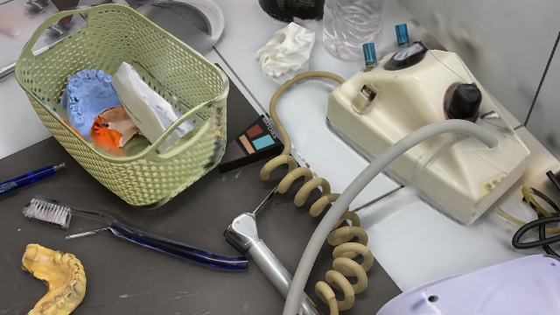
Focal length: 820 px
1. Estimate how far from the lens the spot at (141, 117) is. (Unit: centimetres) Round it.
72
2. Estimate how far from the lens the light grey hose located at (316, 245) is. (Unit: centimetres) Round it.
64
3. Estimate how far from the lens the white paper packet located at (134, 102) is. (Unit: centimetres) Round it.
72
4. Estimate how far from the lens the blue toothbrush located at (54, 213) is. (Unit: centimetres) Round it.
68
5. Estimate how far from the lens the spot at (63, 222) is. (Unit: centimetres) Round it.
68
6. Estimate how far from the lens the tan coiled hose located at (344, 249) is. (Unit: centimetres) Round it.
65
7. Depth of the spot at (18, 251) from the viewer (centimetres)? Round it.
67
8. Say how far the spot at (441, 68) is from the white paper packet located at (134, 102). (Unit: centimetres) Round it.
27
